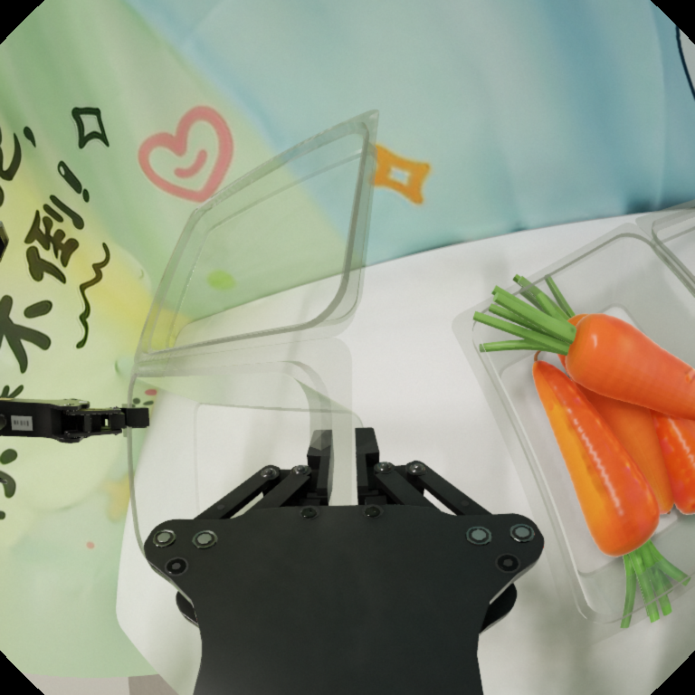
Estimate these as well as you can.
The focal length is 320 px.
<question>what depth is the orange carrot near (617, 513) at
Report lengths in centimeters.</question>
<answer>10.8 cm from the camera.</answer>
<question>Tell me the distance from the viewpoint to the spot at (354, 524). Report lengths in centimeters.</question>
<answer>Around 6.4 cm.</answer>
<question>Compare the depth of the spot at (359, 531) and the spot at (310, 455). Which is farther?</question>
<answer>I think the spot at (310, 455).</answer>
